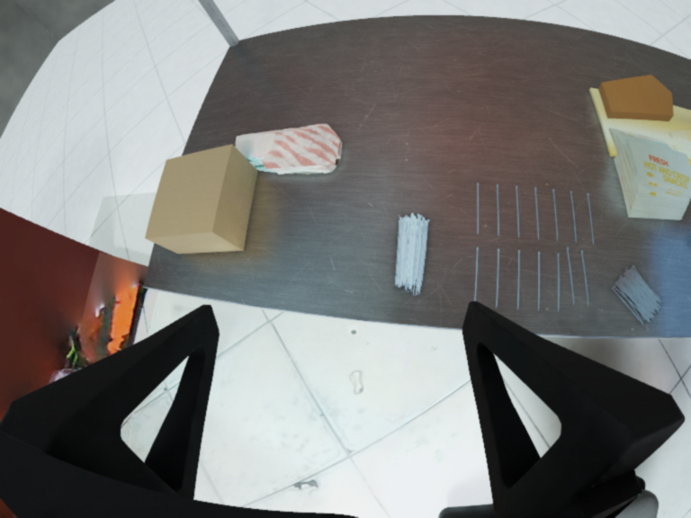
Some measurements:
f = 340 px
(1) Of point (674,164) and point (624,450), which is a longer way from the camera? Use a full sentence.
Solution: From the camera's viewpoint, the farther of point (674,164) and point (624,450) is point (674,164).
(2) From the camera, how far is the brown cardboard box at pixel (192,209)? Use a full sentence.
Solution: From the viewpoint of this photo, the brown cardboard box at pixel (192,209) is 662 mm away.
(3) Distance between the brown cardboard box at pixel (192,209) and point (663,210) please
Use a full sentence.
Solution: A straight line from the brown cardboard box at pixel (192,209) to point (663,210) would be 1030 mm long.
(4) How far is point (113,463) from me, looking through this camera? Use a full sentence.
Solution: The distance from the camera to point (113,463) is 50 mm.
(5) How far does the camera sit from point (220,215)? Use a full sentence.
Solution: In camera coordinates, point (220,215) has a depth of 658 mm.
